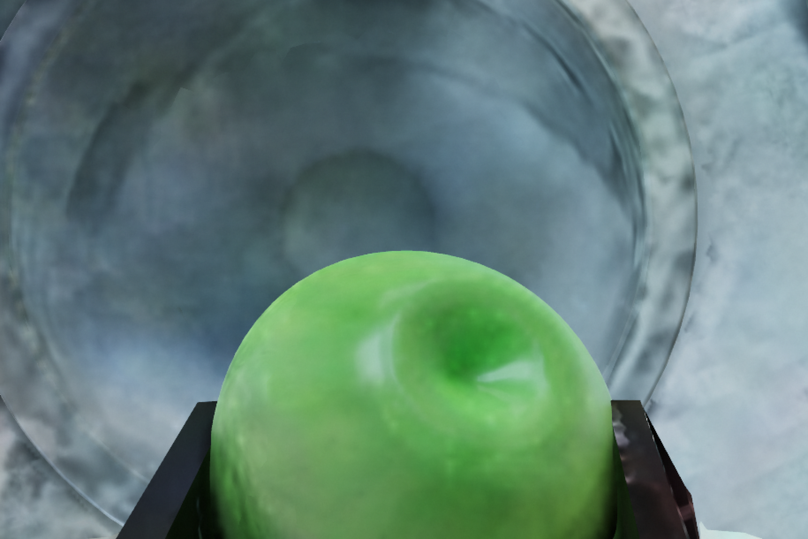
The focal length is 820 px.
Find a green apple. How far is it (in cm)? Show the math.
Location: (444, 402)
Opposite edges: (210, 468), (616, 468)
Span in the image = 616 - 210 = 406 px
Physical span ≈ 5.6 cm
Distance = focal length · physical span / span in the image = 820 · 5.6 / 406 = 11.3 cm
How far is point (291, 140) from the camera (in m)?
0.244
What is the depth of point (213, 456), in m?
0.116
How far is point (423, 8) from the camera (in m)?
0.220
